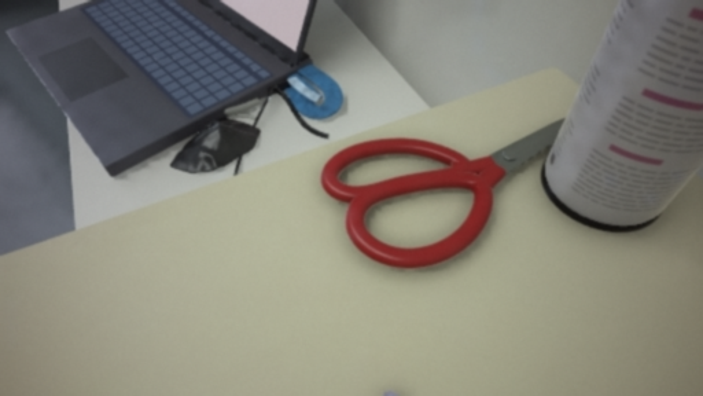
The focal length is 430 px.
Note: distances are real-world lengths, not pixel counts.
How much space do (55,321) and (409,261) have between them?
0.165m

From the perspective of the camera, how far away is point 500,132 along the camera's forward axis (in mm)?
268

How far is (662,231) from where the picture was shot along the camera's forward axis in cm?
21.9

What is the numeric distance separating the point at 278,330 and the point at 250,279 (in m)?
0.030

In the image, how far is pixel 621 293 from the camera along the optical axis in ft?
0.653

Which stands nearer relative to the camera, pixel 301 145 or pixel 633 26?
pixel 633 26

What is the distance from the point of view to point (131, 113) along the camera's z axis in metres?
0.489

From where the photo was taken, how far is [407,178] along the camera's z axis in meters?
0.235

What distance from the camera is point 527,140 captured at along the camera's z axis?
0.832 ft

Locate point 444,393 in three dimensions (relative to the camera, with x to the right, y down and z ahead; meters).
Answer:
(0.037, 0.078, 0.174)

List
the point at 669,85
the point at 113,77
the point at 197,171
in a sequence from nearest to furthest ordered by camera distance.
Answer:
the point at 669,85 → the point at 197,171 → the point at 113,77

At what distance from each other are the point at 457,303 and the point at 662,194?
0.342 ft

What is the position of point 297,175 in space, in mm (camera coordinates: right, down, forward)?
(-31, -13, 250)

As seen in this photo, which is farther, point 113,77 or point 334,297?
point 113,77

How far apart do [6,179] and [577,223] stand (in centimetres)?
160.0

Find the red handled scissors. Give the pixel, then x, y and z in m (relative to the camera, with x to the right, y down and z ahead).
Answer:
(504,161), at (0.086, -0.020, 0.244)

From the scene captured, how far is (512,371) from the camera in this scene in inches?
7.04

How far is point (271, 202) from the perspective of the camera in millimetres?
238
